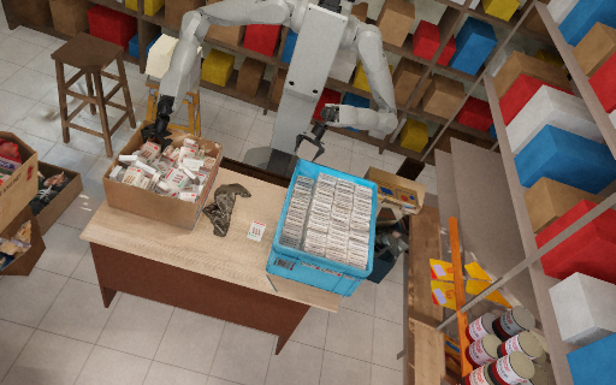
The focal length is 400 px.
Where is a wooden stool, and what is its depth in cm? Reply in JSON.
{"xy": [102, 54], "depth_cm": 253.3}
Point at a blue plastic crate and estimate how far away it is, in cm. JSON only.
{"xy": [307, 231], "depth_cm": 177.1}
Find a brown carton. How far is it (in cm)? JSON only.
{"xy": [398, 185], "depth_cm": 276.1}
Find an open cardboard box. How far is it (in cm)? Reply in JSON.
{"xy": [165, 211], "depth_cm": 177.1}
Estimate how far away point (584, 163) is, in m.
1.829
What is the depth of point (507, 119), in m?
2.306
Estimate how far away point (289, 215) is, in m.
1.883
